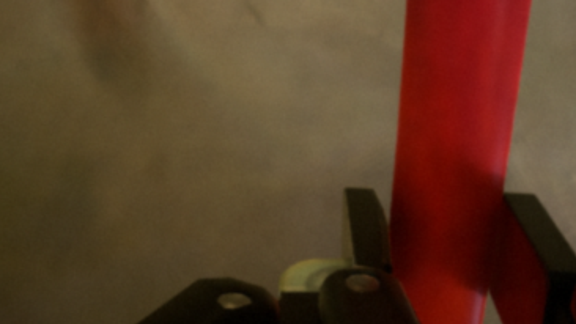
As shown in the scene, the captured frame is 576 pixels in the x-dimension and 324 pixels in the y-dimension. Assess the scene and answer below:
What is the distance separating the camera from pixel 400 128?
6.25 inches

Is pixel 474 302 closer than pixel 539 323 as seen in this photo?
No

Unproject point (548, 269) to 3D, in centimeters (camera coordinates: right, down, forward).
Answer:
(4.1, 1.7, 13.5)

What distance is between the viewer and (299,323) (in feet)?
0.404

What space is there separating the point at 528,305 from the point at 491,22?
0.048m

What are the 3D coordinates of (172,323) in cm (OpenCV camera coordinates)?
(-1.5, 2.1, 11.2)

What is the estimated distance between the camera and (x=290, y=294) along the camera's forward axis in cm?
13.1

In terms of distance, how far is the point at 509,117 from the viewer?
0.156 metres

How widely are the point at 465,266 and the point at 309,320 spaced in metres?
0.051

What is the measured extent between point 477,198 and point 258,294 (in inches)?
2.25

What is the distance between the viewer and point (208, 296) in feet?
0.389

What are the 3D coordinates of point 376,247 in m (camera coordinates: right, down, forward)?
(0.014, 0.014, 0.141)

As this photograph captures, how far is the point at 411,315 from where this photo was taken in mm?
116

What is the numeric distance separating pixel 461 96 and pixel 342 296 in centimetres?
5.0

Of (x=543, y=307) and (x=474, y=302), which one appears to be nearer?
(x=543, y=307)

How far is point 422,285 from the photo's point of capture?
16.6cm

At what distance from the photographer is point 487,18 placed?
0.147m

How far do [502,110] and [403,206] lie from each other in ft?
0.084

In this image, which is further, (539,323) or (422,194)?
(422,194)

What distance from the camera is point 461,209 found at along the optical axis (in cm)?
16.0
